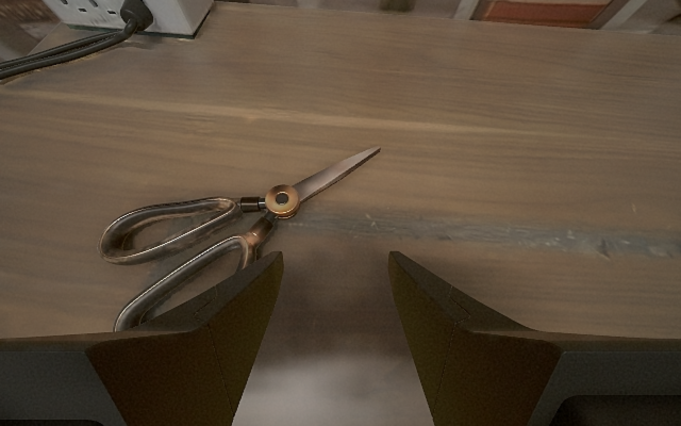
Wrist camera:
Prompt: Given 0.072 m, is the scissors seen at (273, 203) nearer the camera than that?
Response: No

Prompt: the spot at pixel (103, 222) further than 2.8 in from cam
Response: Yes

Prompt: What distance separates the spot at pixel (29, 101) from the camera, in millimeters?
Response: Around 198 mm

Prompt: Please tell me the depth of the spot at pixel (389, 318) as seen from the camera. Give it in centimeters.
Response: Around 13.7 cm

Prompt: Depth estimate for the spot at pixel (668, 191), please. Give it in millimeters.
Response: Around 179 mm

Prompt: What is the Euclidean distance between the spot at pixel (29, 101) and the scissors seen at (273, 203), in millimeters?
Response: Around 253 mm

